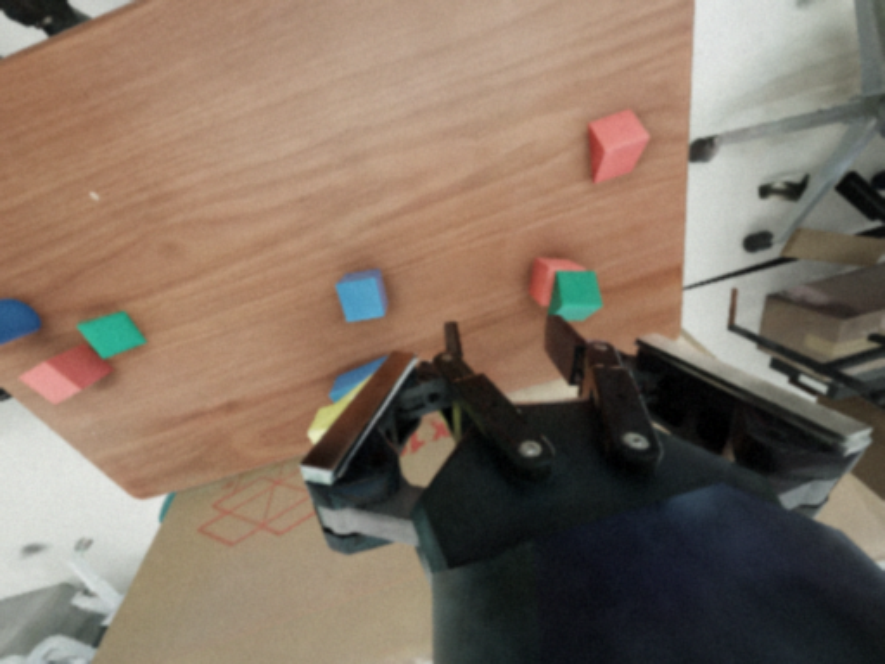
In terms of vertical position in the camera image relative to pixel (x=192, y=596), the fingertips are further up.
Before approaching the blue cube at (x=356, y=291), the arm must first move 92 millimetres left and 7 millimetres up.
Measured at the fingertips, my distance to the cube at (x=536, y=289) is 86 millimetres.
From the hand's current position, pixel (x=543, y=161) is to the right.
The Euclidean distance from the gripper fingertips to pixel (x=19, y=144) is 325 millimetres.
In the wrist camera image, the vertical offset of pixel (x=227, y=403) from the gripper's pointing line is 110 millimetres down.
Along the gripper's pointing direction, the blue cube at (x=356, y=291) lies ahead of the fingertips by 57 millimetres.
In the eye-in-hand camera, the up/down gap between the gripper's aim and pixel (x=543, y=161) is 91 millimetres up.
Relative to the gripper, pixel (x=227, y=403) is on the left.
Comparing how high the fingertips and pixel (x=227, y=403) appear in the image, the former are higher.
